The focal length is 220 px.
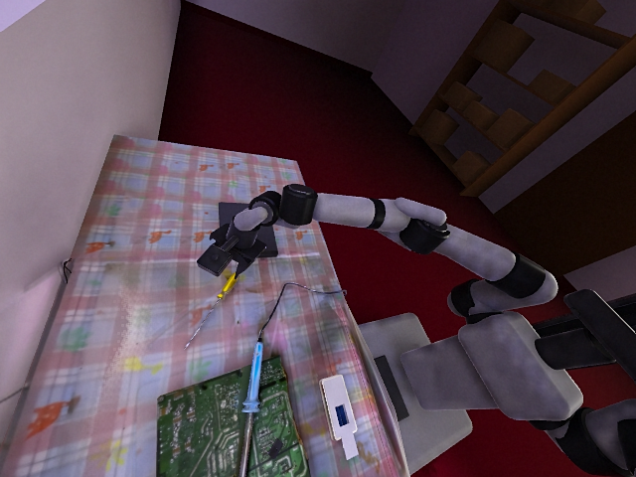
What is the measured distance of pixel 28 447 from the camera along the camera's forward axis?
1.109ft

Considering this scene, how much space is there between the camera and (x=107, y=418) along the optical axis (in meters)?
0.38

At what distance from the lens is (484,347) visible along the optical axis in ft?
1.69

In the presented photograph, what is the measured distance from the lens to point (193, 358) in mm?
472

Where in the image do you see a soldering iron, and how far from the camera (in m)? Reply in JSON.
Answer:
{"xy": [255, 371], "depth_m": 0.434}

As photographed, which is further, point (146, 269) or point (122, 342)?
point (146, 269)

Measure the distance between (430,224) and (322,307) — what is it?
1.201 ft

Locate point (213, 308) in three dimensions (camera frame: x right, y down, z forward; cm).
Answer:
(-24.9, 16.6, 53.1)

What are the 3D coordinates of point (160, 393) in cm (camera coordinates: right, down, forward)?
(-29.8, 29.3, 42.4)

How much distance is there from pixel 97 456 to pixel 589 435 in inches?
33.09

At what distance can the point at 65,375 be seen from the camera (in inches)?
15.56

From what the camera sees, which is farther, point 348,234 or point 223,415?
point 348,234

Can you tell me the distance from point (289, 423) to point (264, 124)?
2.12m

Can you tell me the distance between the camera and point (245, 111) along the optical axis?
2.01 meters

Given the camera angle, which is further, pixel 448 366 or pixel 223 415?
pixel 448 366

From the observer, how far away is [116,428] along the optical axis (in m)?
0.38

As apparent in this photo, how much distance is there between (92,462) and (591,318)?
862 mm

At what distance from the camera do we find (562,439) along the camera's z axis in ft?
1.41
